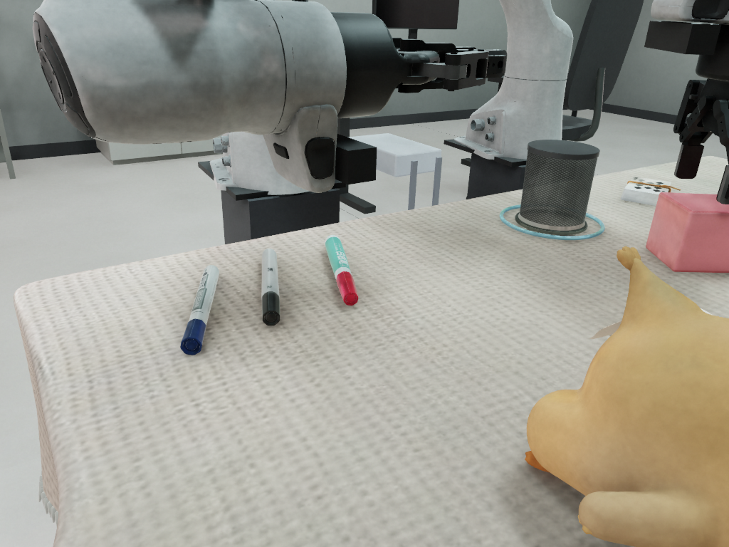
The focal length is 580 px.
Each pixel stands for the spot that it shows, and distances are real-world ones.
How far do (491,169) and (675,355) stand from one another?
2.831 ft

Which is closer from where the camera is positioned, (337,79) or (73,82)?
(73,82)

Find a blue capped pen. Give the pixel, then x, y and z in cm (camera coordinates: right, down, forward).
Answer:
[204,284], at (-14.3, 1.0, 51.8)

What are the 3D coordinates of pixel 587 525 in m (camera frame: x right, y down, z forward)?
(0.098, 0.110, 0.254)

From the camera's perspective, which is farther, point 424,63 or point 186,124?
point 424,63

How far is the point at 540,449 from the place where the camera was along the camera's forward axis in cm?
31.2

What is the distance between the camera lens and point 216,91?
35.0 cm

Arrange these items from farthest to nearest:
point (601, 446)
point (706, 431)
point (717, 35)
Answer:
point (717, 35), point (601, 446), point (706, 431)

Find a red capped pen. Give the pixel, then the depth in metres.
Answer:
(336, 260), 0.576 metres

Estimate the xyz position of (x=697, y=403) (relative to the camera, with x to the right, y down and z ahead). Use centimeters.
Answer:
(14.5, 5.7, 25.3)

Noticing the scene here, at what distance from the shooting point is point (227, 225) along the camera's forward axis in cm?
92.1

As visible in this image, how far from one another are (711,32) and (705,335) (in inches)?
14.62

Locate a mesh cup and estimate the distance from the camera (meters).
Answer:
(554, 204), 0.697 meters

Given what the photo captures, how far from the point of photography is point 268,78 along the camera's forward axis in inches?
14.43

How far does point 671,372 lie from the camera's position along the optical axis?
0.265 metres

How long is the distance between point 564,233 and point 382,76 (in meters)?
0.379

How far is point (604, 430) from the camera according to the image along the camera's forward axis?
27.8cm

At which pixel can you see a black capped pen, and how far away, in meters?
(268, 272), 0.545 meters

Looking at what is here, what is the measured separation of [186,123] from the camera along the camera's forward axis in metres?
0.355

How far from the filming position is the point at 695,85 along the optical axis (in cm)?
62.7

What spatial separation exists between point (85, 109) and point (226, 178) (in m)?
0.540
